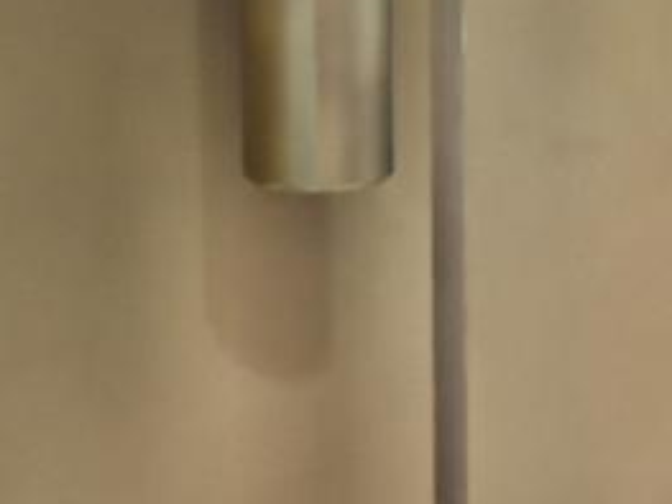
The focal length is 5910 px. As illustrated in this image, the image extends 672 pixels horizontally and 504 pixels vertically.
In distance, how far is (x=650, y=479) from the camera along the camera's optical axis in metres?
0.529

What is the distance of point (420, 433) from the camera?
508 mm

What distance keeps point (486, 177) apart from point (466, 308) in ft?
0.037

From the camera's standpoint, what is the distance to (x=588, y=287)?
0.520 m

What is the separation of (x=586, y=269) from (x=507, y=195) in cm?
1.3

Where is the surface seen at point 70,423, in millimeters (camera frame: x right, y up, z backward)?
(-22, -14, -479)

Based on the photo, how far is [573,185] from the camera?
20.37 inches

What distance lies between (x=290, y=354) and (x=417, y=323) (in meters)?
0.015

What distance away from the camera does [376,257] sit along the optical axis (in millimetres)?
501

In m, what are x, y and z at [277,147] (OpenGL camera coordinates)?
(-0.005, 0.008, -0.460)

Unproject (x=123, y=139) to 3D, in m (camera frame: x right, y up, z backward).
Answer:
(-0.017, 0.009, -0.479)

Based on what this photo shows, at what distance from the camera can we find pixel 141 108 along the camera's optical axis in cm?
48.0

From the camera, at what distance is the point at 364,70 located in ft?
1.508

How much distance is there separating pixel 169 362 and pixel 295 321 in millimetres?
14

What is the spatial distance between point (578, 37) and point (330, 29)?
0.202 feet

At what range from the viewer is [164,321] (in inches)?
19.10

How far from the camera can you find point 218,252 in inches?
19.23
